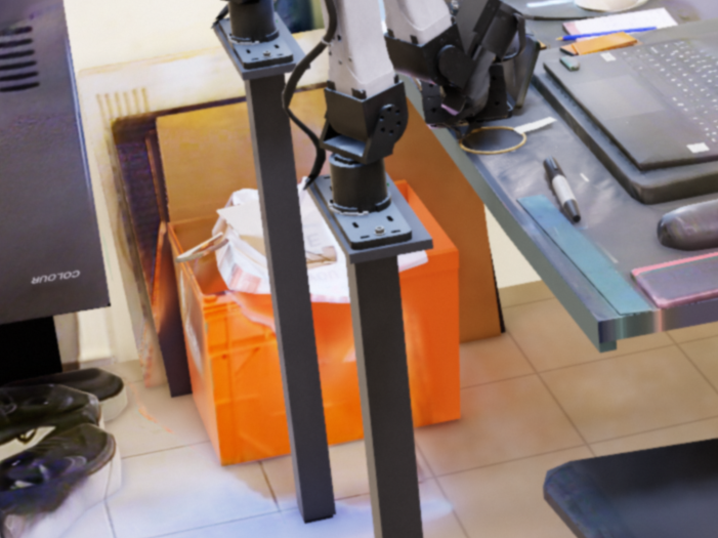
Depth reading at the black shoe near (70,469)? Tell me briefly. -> 3.34 m.
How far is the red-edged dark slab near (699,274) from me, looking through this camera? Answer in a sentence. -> The camera is 2.16 m from the red-edged dark slab near (699,274).
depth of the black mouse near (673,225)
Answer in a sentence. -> That's 2.23 m.
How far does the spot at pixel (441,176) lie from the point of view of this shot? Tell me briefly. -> Roughly 3.67 m from the viewpoint.
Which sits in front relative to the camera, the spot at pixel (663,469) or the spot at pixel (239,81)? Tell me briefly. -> The spot at pixel (663,469), it seems.
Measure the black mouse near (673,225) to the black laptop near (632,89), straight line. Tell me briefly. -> Straight line: 0.37 m.
